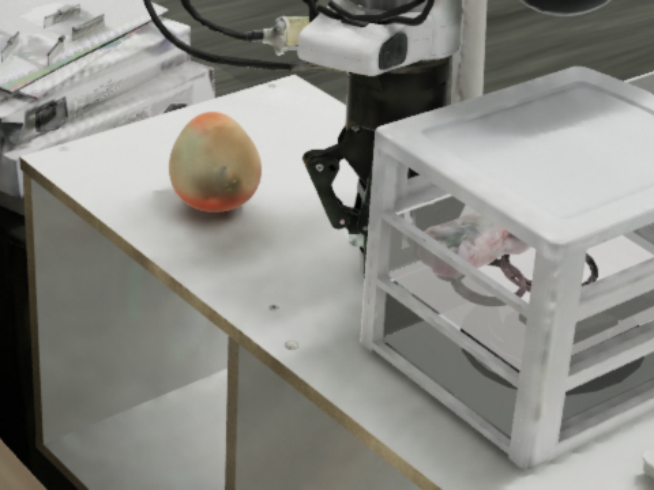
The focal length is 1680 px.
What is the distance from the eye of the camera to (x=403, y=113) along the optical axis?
1202 millimetres

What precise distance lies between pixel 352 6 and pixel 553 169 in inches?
7.76

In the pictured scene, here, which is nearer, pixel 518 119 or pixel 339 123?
pixel 518 119

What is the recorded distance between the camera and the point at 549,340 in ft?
3.428

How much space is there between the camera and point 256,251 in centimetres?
131.3

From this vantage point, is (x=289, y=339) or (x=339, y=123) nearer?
(x=289, y=339)

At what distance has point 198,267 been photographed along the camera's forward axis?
128.9cm

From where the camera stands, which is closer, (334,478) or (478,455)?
(478,455)

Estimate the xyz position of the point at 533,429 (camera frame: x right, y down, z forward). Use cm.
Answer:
(13.3, 11.9, 108.0)

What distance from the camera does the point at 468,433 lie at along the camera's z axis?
3.700 feet

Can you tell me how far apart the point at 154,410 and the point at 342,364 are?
474 millimetres

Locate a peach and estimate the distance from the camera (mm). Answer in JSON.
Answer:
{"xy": [224, 174], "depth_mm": 1322}

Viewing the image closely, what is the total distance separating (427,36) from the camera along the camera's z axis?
117.2cm

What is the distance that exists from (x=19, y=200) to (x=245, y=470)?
75.8 cm

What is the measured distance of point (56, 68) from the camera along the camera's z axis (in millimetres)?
1950

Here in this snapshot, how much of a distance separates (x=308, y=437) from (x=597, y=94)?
1.179 feet

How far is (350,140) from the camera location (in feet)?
4.042

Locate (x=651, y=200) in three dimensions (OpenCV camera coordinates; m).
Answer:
(0.205, -0.028, 1.057)
